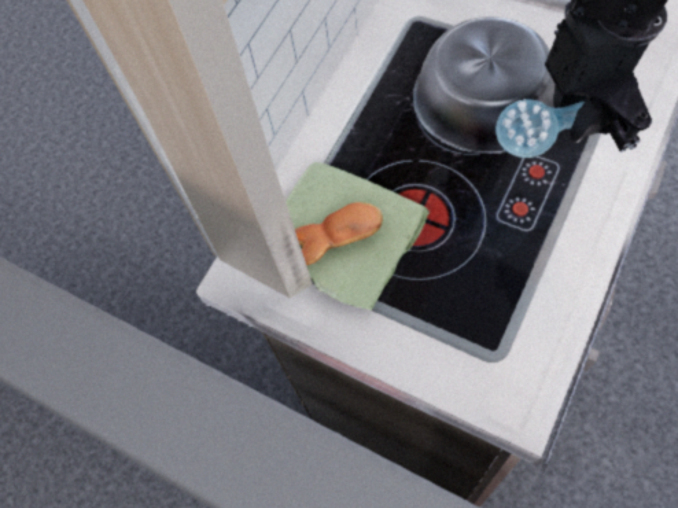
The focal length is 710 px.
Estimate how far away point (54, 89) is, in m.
1.55
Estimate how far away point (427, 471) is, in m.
1.01
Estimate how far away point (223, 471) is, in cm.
25.8
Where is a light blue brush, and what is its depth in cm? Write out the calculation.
Pixel: (533, 124)
Edge pixels: (538, 154), (540, 101)
Span in pixels = √((540 − 538)² + (154 − 101)²) = 53 px
Real span ≈ 3.7 cm
Depth = focal length × real span / span in pixels = 710 × 3.7 / 53 = 49.6 cm
